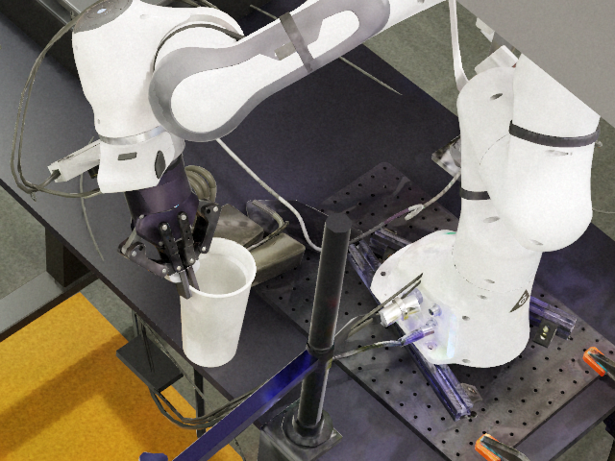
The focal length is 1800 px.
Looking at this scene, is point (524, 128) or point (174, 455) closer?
point (524, 128)

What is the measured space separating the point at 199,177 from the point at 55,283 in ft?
3.083

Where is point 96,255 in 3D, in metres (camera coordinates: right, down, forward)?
(-0.291, 0.035, 2.477)

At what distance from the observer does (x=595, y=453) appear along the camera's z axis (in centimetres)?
338.2

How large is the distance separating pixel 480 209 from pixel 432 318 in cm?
20.8

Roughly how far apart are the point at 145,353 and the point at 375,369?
366mm

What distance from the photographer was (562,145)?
6.701 ft

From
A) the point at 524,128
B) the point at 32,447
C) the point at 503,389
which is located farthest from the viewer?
the point at 32,447

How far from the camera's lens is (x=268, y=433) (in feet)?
7.554

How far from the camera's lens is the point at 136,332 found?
8.719 ft

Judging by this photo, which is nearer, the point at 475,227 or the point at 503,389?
the point at 475,227

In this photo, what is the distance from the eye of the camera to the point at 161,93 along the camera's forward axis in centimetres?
180.9

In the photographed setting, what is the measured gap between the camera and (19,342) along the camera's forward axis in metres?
3.423

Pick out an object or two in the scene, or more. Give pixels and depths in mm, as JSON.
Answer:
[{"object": "thin cable", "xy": [455, 179], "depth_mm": 2523}, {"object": "cup", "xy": [219, 265], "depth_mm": 2118}]

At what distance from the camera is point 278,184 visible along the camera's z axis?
259.0 cm

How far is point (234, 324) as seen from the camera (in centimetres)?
210.1

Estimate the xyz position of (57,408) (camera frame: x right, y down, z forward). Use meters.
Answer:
(-0.465, 0.331, 3.334)

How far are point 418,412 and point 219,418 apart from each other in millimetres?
261
